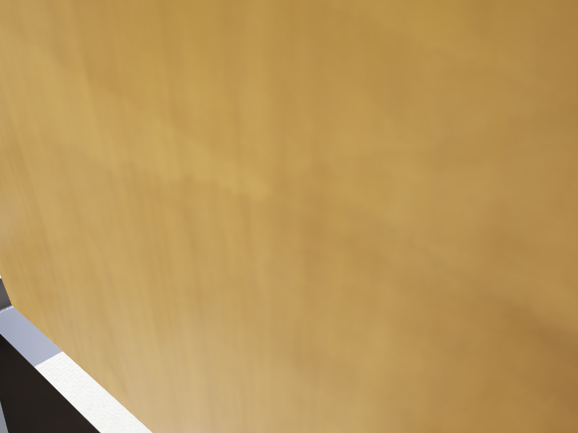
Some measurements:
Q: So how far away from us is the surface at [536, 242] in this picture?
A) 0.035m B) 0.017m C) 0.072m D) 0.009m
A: C
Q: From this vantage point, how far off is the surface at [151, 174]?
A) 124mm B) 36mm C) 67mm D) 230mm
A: A
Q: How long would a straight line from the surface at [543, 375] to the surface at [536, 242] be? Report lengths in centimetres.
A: 2.0cm
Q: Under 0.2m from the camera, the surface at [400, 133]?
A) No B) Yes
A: B
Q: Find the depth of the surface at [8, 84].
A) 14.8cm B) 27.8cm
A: A
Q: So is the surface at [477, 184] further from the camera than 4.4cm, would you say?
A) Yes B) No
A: A
